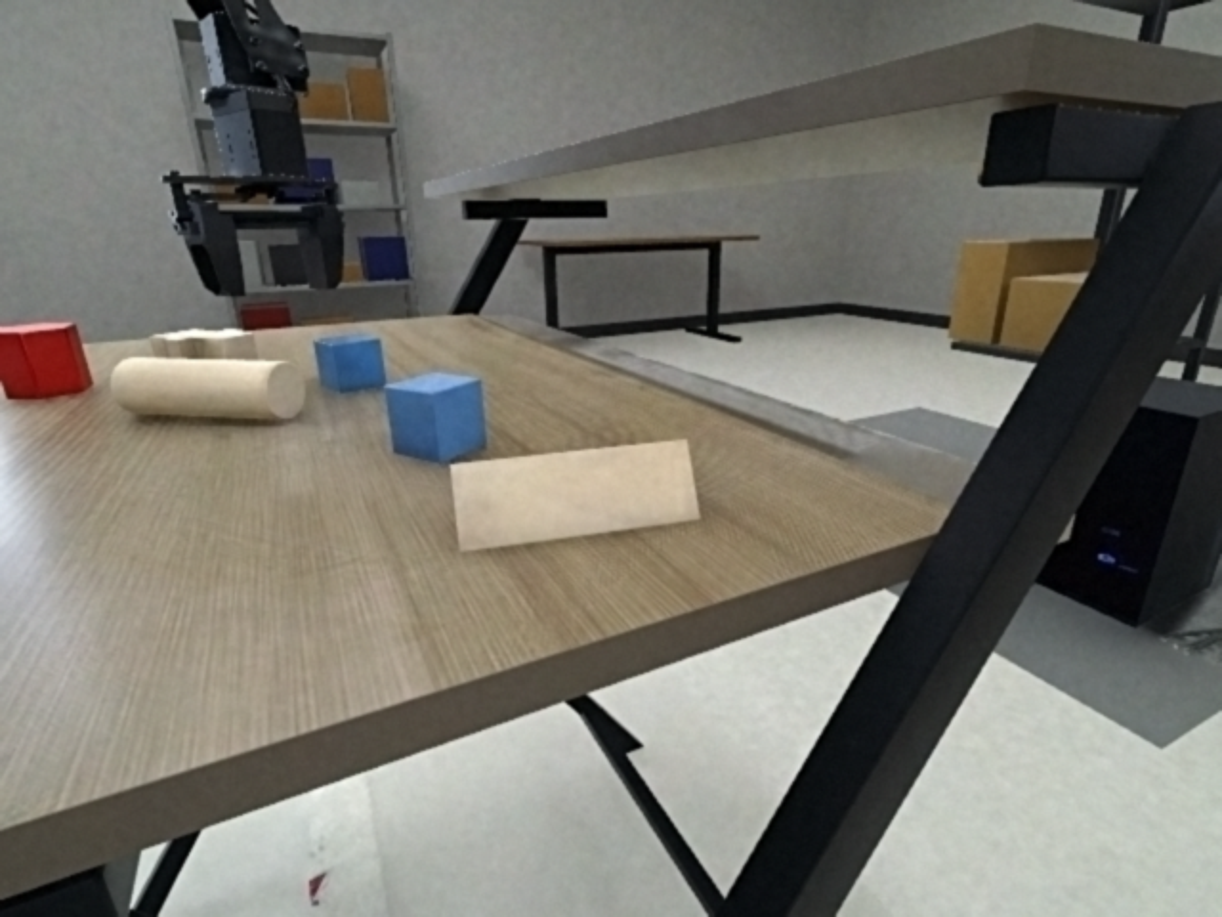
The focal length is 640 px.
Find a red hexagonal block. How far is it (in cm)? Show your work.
Pixel: (42, 365)
Opposite edges: (40, 323), (48, 397)
Size in pixels = sqrt((48 - 40)^2 + (397 - 323)^2) = 74 px
Real size ≈ 4.6 cm
Distance from the camera = focal length * real size / size in pixels = 640 * 4.6 / 74 = 39.8 cm
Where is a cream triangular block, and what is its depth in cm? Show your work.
Pixel: (516, 503)
Opposite edges: (454, 508), (694, 481)
Size in pixels = sqrt((694 - 454)^2 + (508 - 481)^2) = 242 px
Real size ≈ 7.9 cm
Distance from the camera = focal length * real size / size in pixels = 640 * 7.9 / 242 = 20.9 cm
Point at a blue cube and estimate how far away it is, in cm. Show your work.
Pixel: (340, 362)
Opposite edges: (317, 367), (383, 358)
Size in pixels = sqrt((383 - 317)^2 + (367 - 358)^2) = 67 px
Real size ≈ 4.2 cm
Distance from the camera = focal length * real size / size in pixels = 640 * 4.2 / 67 = 40.1 cm
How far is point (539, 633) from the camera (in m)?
0.159
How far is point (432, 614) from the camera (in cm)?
16.7
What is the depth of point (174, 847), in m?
0.780
